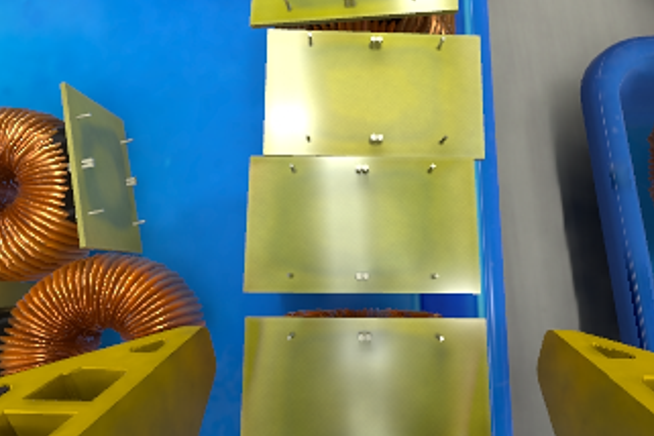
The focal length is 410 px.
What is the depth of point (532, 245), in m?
0.149
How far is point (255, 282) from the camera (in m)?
0.087
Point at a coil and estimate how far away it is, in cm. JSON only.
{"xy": [363, 388], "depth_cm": 8.4}
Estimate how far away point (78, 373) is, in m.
0.072
